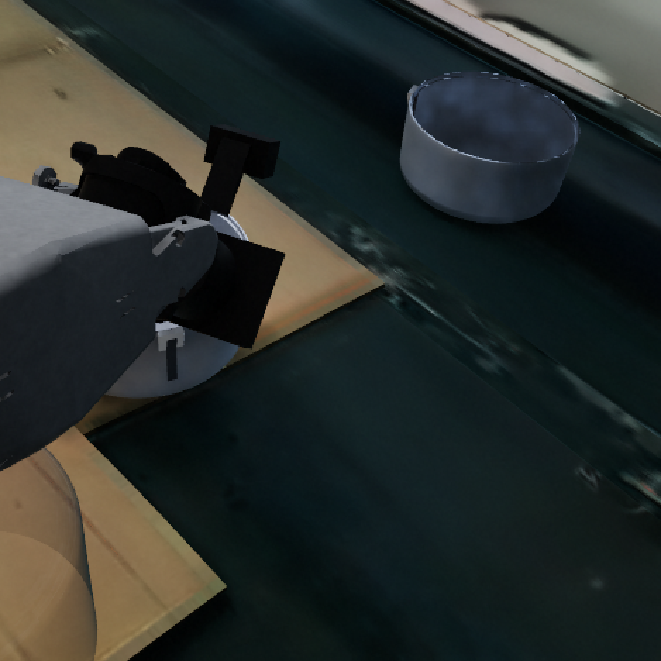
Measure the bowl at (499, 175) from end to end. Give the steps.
True size: about 16.2 cm
Opposite edges: (403, 137), (570, 158)
Size in the image = sqrt((570 - 403)^2 + (158 - 137)^2) = 168 px
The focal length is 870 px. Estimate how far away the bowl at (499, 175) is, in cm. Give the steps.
Distance = focal length * true size / size in the image = 870 * 16.2 / 168 = 83.9 cm
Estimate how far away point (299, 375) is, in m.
0.69
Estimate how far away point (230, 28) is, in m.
1.11
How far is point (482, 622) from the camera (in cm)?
55.9
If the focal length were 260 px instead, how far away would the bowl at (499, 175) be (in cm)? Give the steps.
Distance = focal length * true size / size in the image = 260 * 16.2 / 168 = 25.1 cm
